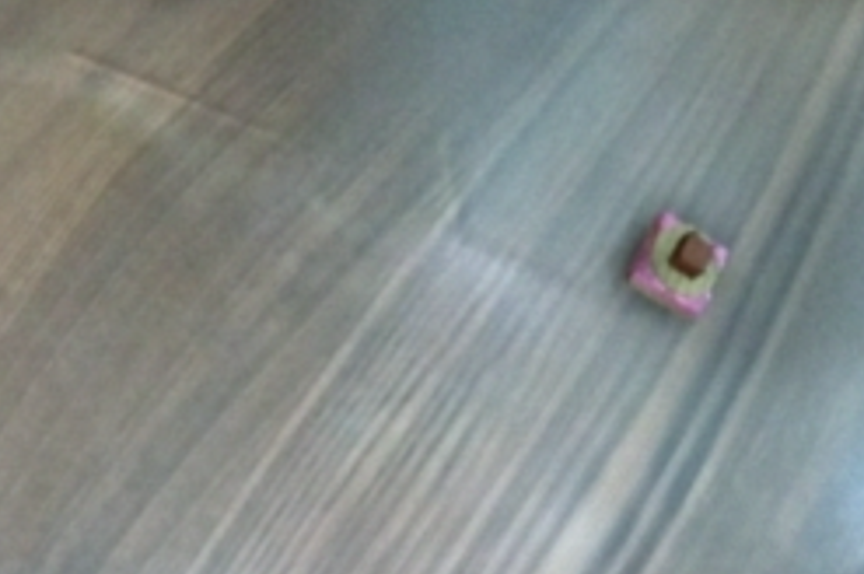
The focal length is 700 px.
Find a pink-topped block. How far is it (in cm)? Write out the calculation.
Pixel: (673, 264)
Edges: (640, 247), (713, 284)
Apparent size = sqrt((713 - 640)**2 + (284 - 247)**2) = 82 px
True size ~ 3.2 cm
Distance = focal length * true size / apparent size = 700 * 3.2 / 82 = 27.3 cm
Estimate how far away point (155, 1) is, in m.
0.25
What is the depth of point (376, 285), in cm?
25.6
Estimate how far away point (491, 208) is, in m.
0.27
